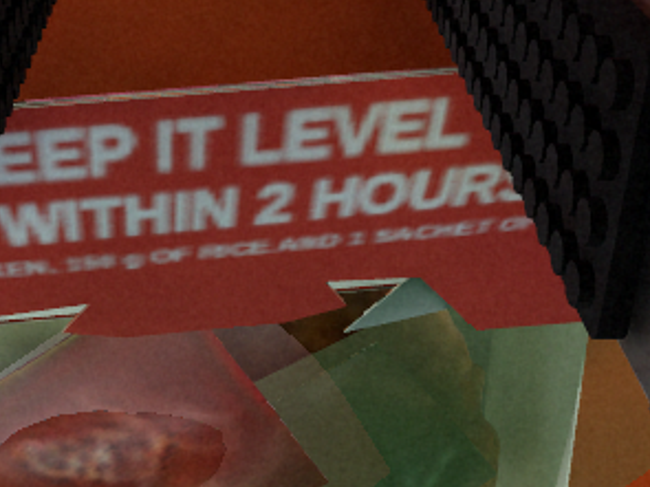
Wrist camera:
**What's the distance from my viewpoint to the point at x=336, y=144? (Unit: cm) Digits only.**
12.3

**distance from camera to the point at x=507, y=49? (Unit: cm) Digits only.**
9.6

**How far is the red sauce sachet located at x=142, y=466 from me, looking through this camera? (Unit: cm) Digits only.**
23.4

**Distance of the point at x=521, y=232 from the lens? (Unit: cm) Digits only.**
14.4

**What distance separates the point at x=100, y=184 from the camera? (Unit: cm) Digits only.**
11.9

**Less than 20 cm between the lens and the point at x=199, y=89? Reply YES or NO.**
YES

